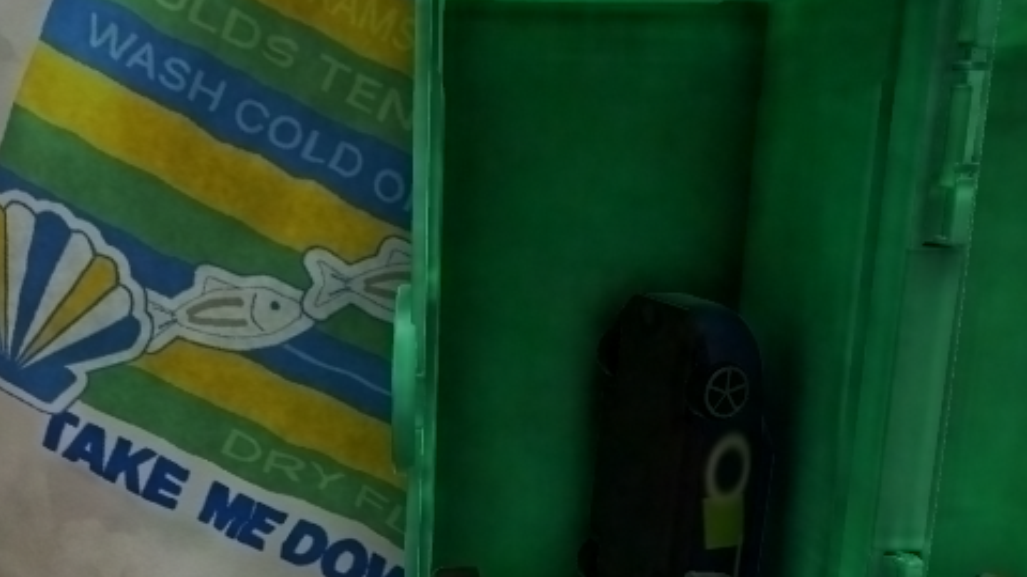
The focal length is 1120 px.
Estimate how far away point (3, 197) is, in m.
0.227
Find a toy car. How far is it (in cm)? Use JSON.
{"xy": [657, 505], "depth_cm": 20.8}
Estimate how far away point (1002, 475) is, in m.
0.231
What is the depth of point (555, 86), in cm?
21.5
